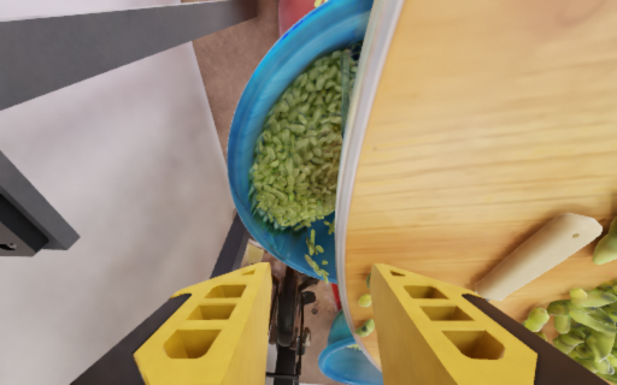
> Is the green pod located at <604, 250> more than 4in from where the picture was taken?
Yes
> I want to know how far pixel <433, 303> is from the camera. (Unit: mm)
It's roughly 69mm from the lens.
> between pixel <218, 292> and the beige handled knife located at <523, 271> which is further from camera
The beige handled knife located at <523, 271>.
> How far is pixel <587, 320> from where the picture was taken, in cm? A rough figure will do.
Estimated at 18cm.
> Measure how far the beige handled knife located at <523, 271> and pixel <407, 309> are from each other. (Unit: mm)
139mm
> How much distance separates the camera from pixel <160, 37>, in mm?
Approximately 293mm.
